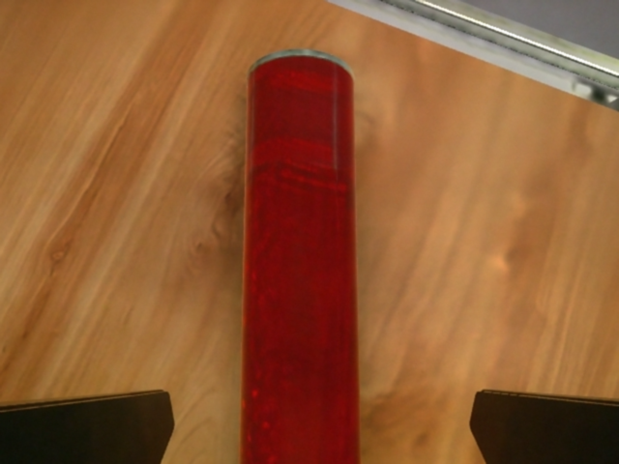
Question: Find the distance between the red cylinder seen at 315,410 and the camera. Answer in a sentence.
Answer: I'd say 4.2 inches.

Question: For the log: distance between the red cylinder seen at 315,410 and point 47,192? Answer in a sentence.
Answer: My estimate is 5.4 inches.

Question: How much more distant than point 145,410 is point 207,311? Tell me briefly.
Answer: By about 2.8 inches.

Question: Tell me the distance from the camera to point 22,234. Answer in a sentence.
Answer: It's roughly 6.0 inches from the lens.

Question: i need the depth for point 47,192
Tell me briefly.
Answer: Roughly 6.1 inches from the viewpoint.

